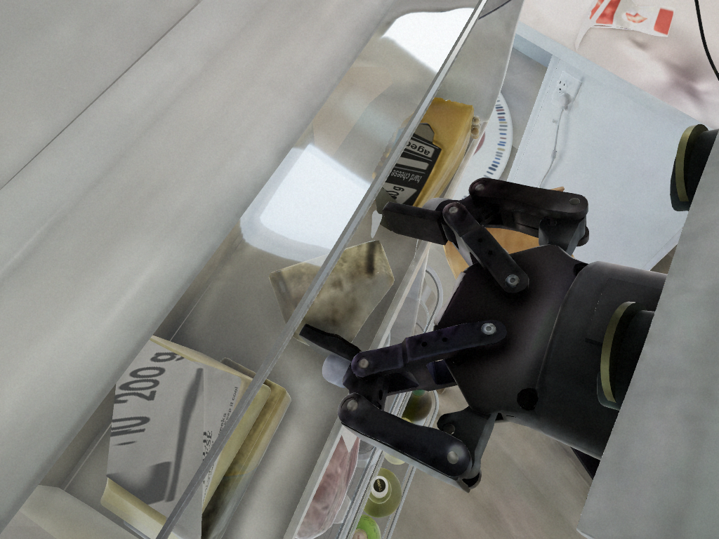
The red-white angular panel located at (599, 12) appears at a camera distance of 131 centimetres.
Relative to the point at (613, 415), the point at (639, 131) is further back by 110 centimetres.
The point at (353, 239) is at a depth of 29 centimetres.
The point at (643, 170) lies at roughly 131 centimetres from the camera.
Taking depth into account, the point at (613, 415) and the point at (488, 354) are 5 centimetres apart.
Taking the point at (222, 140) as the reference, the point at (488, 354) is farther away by 5 centimetres.
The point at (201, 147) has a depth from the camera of 13 centimetres.
